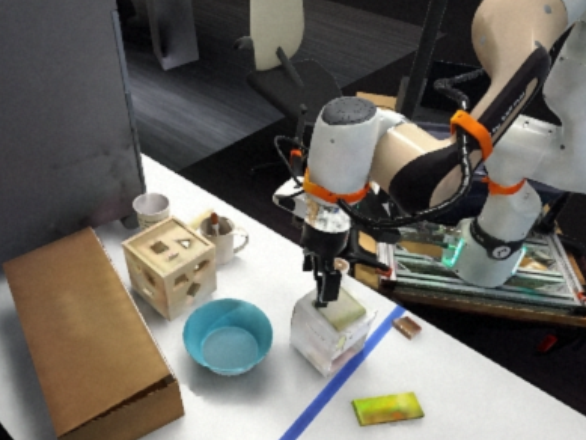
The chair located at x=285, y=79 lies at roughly 2.564 m from the camera.
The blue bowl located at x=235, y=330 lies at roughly 0.938 m from the camera.
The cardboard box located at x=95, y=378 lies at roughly 0.671 m from the camera.
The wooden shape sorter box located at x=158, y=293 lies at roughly 0.904 m from the camera.
